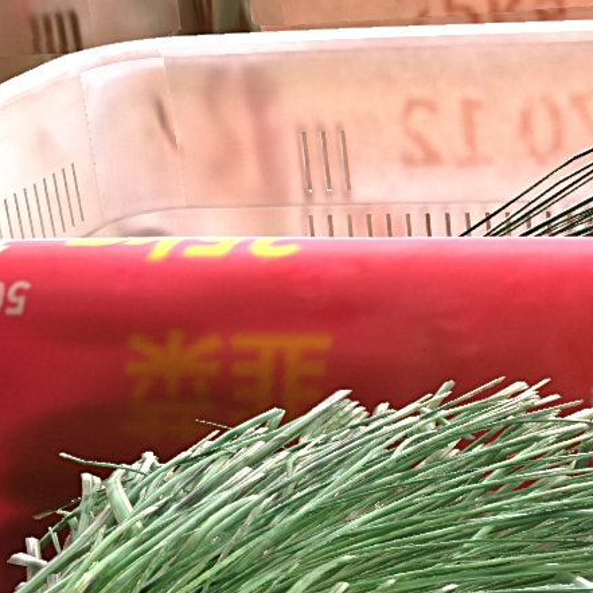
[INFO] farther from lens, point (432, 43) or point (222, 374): point (432, 43)
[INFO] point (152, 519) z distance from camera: 1.21 m
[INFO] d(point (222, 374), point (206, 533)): 0.34 m
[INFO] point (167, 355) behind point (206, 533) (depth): 0.35 m
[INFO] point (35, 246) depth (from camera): 1.50 m
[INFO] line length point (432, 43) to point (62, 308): 0.48 m
